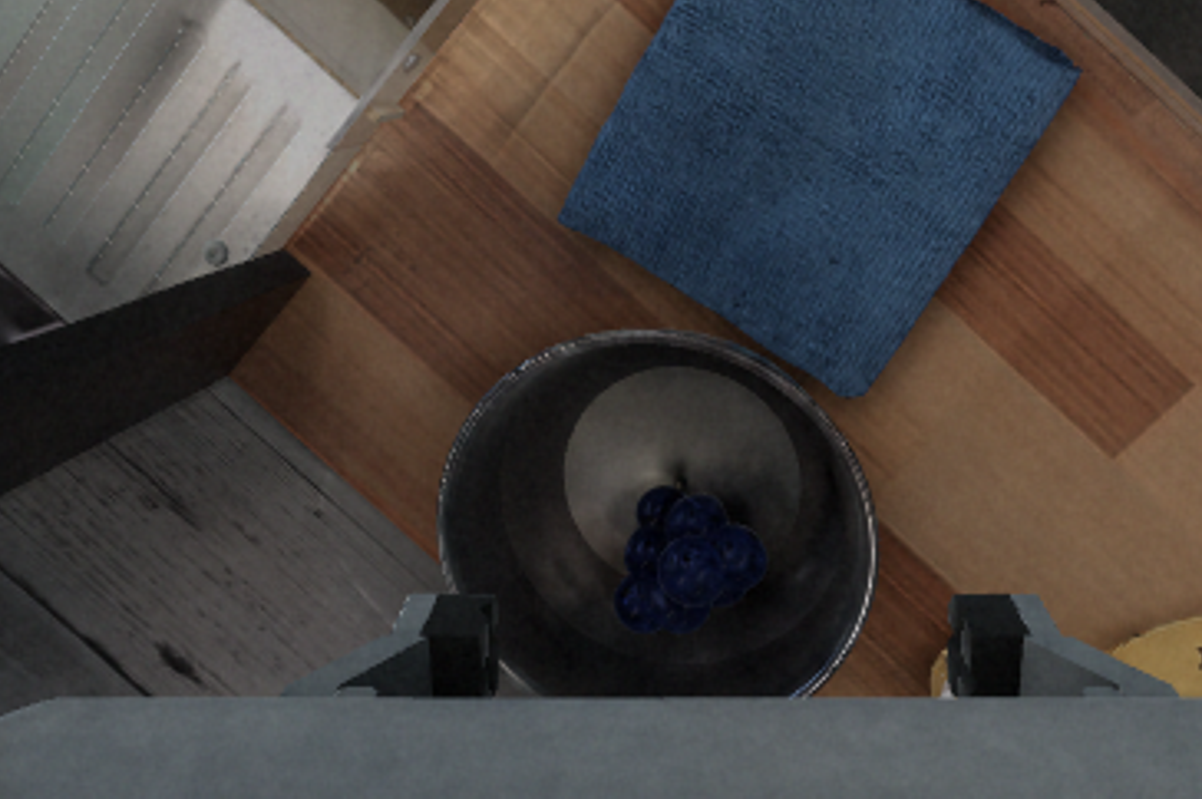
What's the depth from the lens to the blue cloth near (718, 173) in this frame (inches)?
Around 13.1 inches.
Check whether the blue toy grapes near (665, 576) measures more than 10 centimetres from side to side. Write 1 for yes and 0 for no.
0
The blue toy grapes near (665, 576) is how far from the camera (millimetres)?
Around 334 millimetres.
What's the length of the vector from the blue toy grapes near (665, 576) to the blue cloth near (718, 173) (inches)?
Around 4.4 inches.
